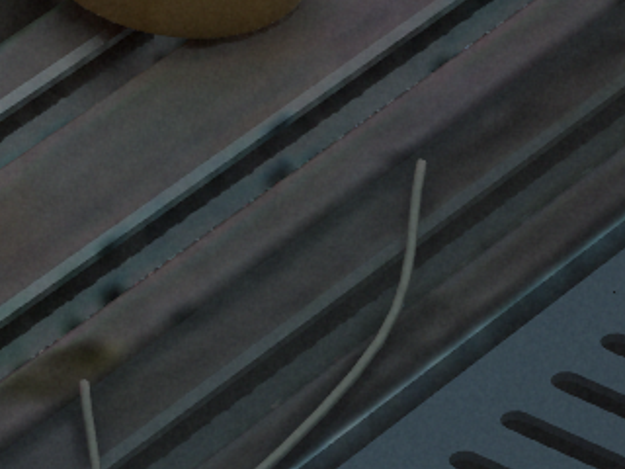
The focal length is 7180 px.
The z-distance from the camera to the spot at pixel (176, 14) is 95.7 cm.
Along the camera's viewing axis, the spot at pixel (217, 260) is 91.9 cm out.
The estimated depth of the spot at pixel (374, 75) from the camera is 96.8 cm.
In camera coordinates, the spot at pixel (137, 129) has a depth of 94.4 cm.
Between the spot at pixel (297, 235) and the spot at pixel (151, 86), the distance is 3.9 cm.
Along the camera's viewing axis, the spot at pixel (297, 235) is 92.4 cm out.
